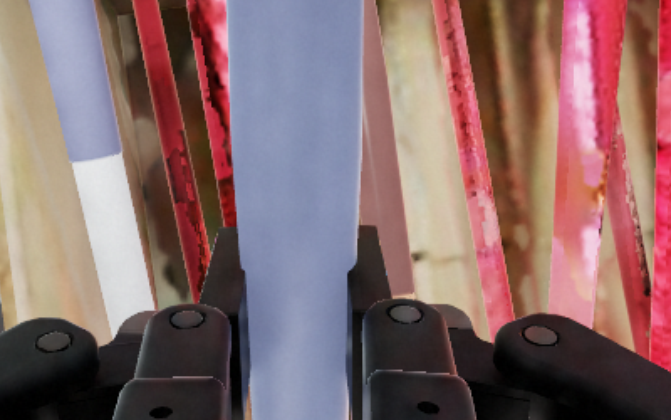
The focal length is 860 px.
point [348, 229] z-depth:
14.2 cm
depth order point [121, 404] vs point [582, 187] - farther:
point [582, 187]
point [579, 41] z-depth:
28.4 cm
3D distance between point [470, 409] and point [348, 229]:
5.1 cm
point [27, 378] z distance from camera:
10.9 cm
